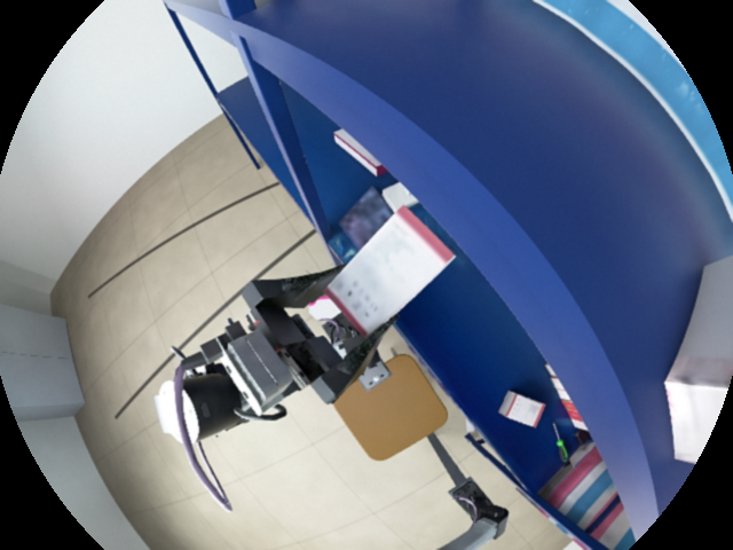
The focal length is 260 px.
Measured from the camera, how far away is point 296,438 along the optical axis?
1231 mm

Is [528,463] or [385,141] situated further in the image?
[528,463]

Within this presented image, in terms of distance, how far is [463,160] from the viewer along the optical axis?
8.6 cm

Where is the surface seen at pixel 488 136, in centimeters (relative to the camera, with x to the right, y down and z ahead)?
(5.0, -5.7, 8.9)

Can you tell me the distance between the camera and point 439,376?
645 millimetres

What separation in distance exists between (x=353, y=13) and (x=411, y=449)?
1.607m

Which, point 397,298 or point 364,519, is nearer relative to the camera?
point 397,298

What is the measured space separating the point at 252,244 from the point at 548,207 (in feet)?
5.358

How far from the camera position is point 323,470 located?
1.181m

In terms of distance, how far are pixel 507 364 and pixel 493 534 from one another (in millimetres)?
489

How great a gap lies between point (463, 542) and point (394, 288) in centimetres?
64.7

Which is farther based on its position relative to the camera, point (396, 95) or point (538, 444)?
point (538, 444)

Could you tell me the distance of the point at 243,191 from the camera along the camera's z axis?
1607 millimetres

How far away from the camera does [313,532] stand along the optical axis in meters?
1.055

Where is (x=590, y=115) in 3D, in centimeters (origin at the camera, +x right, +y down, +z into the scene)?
(14.0, -10.0, 9.9)

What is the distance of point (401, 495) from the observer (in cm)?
113.1

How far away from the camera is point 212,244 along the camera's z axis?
4.979ft

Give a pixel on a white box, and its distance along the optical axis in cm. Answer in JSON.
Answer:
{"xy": [373, 292], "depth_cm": 25.8}
